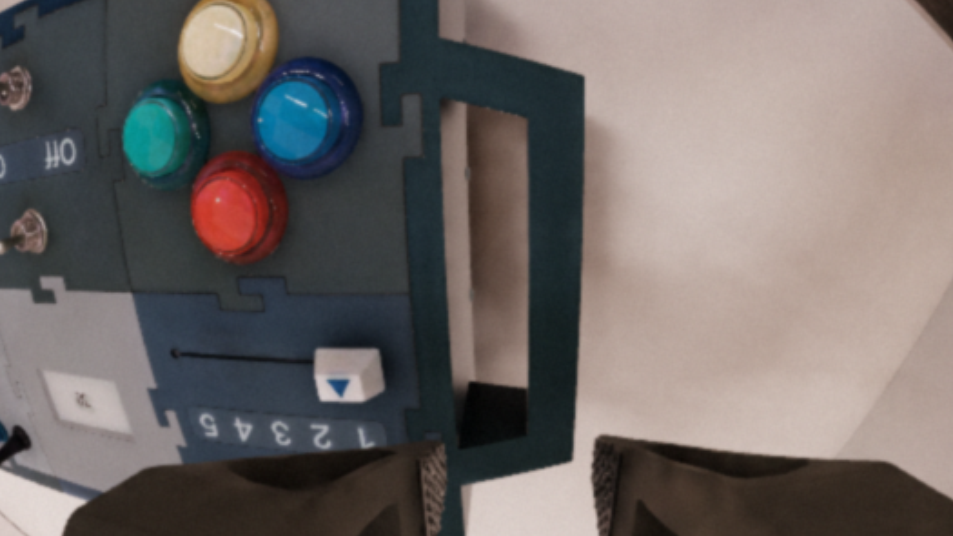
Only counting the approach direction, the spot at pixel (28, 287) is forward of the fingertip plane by 1.5 in.
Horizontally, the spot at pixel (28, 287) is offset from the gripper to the left.
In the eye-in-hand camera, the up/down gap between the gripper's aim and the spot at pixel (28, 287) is 1.2 in up.
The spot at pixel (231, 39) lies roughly 4.9 in from the fingertips.
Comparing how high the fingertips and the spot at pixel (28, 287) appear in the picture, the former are lower.
